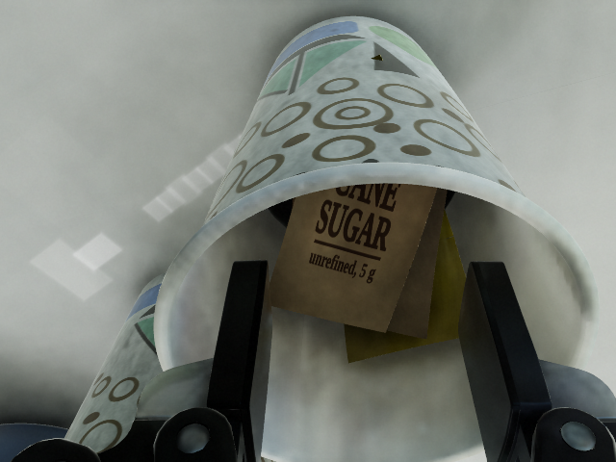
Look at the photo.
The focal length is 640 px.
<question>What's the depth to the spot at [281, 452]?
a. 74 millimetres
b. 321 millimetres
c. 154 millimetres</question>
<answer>c.</answer>
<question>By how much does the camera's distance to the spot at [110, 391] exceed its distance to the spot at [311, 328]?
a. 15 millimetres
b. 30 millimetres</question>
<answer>b.</answer>
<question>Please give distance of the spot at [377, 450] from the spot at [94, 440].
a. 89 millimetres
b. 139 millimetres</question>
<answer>a.</answer>
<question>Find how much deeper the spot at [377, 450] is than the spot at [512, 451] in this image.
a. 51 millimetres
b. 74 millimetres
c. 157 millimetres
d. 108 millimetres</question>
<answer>a.</answer>
